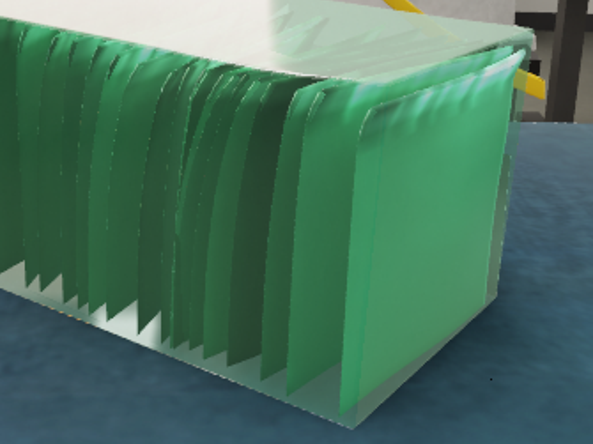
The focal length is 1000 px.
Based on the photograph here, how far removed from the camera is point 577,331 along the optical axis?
324 mm

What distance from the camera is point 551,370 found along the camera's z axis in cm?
30.1

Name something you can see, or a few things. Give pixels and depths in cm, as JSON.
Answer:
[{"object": "green tea bag box", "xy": [300, 122], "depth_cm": 24.7}]

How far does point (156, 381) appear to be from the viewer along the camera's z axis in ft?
0.95

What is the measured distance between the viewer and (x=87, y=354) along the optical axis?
302 millimetres

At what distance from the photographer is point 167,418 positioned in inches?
10.75

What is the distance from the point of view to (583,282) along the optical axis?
0.36 m

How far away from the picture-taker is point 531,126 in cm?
53.1

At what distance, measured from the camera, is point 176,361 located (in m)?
0.30
